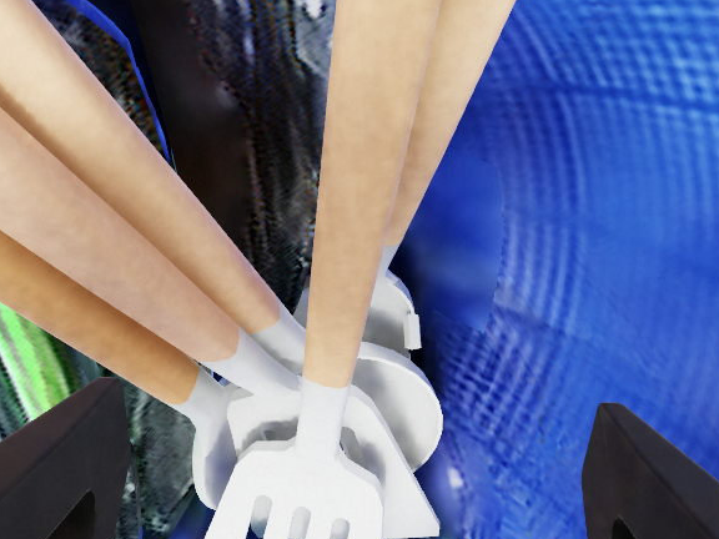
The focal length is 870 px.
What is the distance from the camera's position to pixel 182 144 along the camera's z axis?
25.2 centimetres

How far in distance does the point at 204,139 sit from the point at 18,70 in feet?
0.374

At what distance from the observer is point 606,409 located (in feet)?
0.356

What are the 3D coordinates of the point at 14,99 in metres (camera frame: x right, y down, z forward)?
(-0.057, -0.028, 0.142)

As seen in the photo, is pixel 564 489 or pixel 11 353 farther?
pixel 564 489

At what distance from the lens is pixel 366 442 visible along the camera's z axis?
0.293 m

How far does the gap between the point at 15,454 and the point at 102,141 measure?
0.082 metres

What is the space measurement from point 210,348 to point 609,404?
12.7 centimetres

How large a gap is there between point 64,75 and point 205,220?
0.189ft

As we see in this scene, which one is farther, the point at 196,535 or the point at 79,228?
the point at 196,535

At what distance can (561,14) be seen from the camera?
228 mm

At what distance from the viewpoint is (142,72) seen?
0.881 feet

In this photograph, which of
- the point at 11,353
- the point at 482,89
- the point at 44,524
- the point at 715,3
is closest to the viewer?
the point at 44,524

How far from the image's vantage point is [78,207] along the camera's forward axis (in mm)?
156

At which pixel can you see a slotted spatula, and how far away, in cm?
[371, 107], 15.6 cm

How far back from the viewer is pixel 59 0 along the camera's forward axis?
8.26 inches

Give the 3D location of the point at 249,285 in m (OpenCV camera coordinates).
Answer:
(-0.028, 0.004, 0.218)

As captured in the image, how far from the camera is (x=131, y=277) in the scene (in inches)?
6.92
